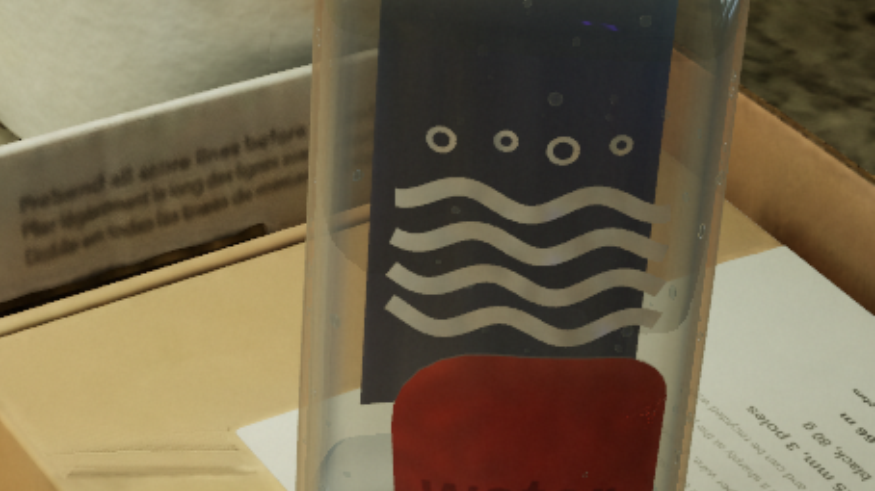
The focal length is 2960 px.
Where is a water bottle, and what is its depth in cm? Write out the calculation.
Pixel: (469, 459)
Edge pixels: (301, 334), (705, 349)
Apparent span = √((705 - 301)² + (349 - 334)²) = 404 px
Real span ≈ 6.0 cm
Distance from the camera = focal length × real span / apparent span = 2960 × 6.0 / 404 = 44.0 cm
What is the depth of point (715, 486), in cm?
52.7
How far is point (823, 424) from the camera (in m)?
0.543
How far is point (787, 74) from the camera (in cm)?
70.8
